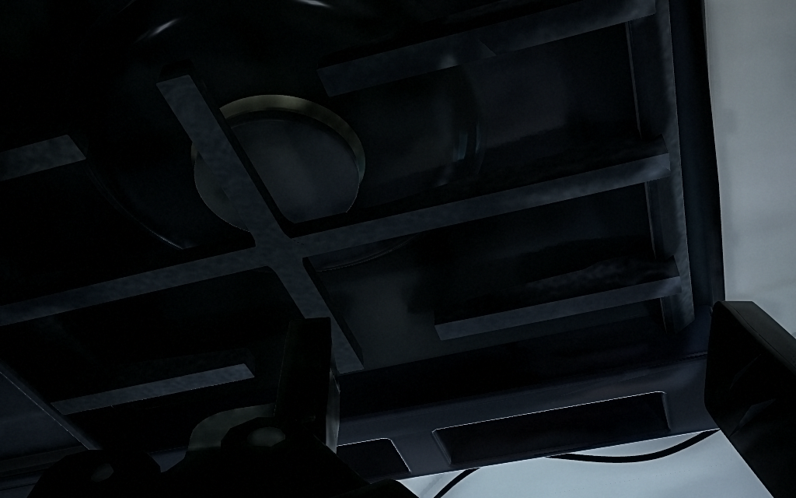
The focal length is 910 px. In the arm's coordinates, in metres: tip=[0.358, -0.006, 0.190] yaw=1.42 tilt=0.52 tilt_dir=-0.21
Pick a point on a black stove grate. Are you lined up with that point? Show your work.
Black stove grate: at (628, 274)
Where the gripper would land: above the picture
Gap right in the picture ~ 0.066 m
Gap up in the picture ~ -0.112 m
Picture right, in the arm's axes = (cos(yaw), sin(yaw)) = (cos(1.42), sin(1.42)) = (0.150, 0.989)
Picture up, in the arm's axes = (-sin(yaw), cos(yaw)) = (-0.989, 0.150)
Move = gap right * picture right + gap up * picture up = 0.066 * (0.150, 0.989) + (-0.112) * (-0.989, 0.150) = (0.121, 0.048) m
New position = tip + move = (0.358, -0.006) + (0.121, 0.048) = (0.479, 0.042) m
Distance to move = sqrt(0.121**2 + 0.048**2) = 0.130 m
Lined up (within 0.02 m)? 0.130 >= 0.02, so no
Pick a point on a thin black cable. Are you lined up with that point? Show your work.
Thin black cable: at (661, 453)
Where the gripper would land: above the picture
Gap right in the picture ~ 0.104 m
Gap up in the picture ~ -0.233 m
Picture right, in the arm's axes = (cos(yaw), sin(yaw)) = (cos(1.42), sin(1.42)) = (0.150, 0.989)
Picture up, in the arm's axes = (-sin(yaw), cos(yaw)) = (-0.989, 0.150)
Move = gap right * picture right + gap up * picture up = 0.104 * (0.150, 0.989) + (-0.233) * (-0.989, 0.150) = (0.246, 0.068) m
New position = tip + move = (0.358, -0.006) + (0.246, 0.068) = (0.604, 0.062) m
Distance to move = sqrt(0.246**2 + 0.068**2) = 0.255 m
Lined up (within 0.02 m)? 0.255 >= 0.02, so no
